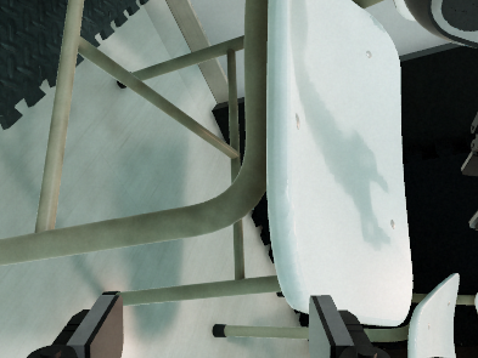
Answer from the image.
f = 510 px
which way to nudge the arm for the spot at pixel (450, 21), left or right

right

What lateral correction lines the TCP up with the spot at pixel (299, 244), in centimetres?

4.2 right

What two moves in the plane perpendicular to the gripper's axis would put the TCP in line with the spot at pixel (437, 32), in centimetres?

14.1 right, 11.8 up

How much further along its pointing direction must the tool tip go to reach the level of the spot at pixel (437, 32), in centimetres? Leave out the unit.

17.6

How much further along its pointing direction must the tool tip go to reach the level of the spot at pixel (450, 21), in centimetres? Leave out the unit.

16.5

wrist cam: the spot at pixel (450, 21) above or below the jaws' center line, how far
Report lengths in centimetres.

12.3 up

